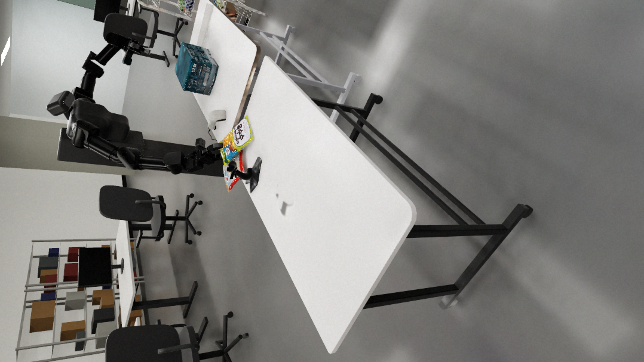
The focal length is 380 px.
Comparing the black scanner stand @ <253, 172> and point <312, 125>, the more distant object is the black scanner stand @ <253, 172>.
The distance of the dark teal crate @ <189, 58> from the green snack bag @ <233, 148> is about 0.67 m.
Measured in 3D, the distance from the black scanner stand @ <253, 172> to point <371, 297> is 0.79 m.
Relative to the camera, point <472, 293> sits at a depth of 1.65 m.
